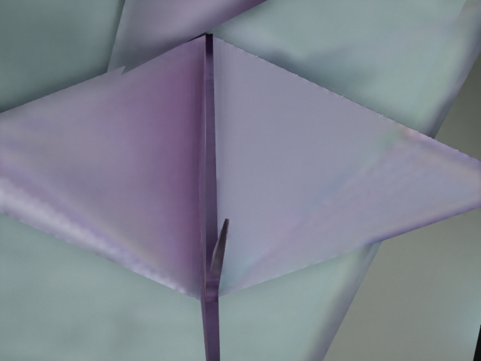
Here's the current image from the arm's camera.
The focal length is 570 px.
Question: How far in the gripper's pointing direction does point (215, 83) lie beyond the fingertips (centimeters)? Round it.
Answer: 6 centimeters

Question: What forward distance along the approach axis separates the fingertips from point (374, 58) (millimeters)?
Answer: 66 millimeters

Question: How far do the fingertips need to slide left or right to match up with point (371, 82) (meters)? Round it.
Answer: 0.03 meters to the right

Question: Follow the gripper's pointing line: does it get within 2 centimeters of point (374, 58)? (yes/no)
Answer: no

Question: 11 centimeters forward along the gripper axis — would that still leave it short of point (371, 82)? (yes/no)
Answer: no

